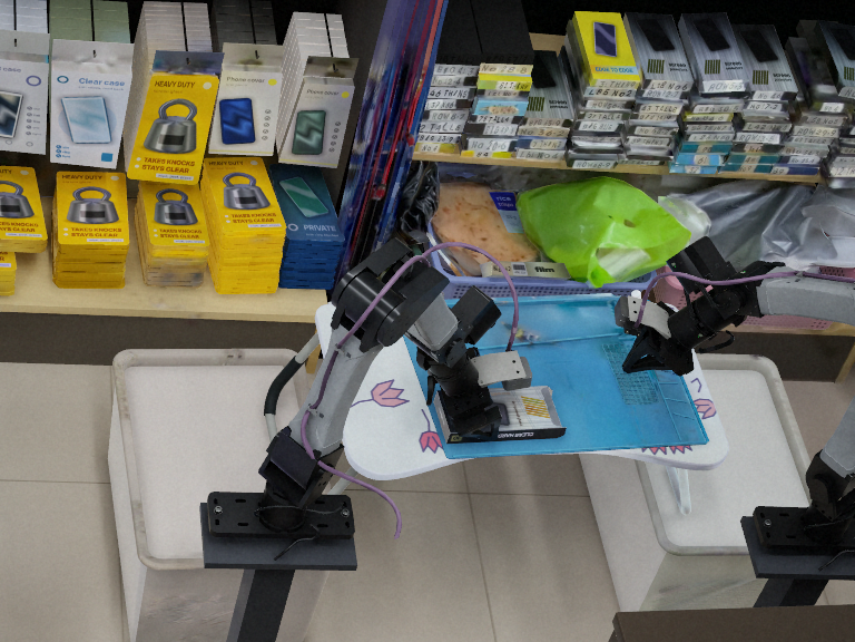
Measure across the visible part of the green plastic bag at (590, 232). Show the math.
Physical size ≈ 24.5 cm
Opposite edges: (533, 245), (672, 215)
Apparent size = √((672 - 533)² + (245 - 215)²) = 142 px
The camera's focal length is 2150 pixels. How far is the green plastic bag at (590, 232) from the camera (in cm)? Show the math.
Distance = focal length × physical size / apparent size = 2150 × 24.5 / 142 = 371.0 cm
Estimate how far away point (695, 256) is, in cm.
306.6
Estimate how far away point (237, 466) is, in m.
3.352
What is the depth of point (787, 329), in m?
3.938
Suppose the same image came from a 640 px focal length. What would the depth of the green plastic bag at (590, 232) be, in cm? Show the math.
Distance = focal length × physical size / apparent size = 640 × 24.5 / 142 = 110.4 cm
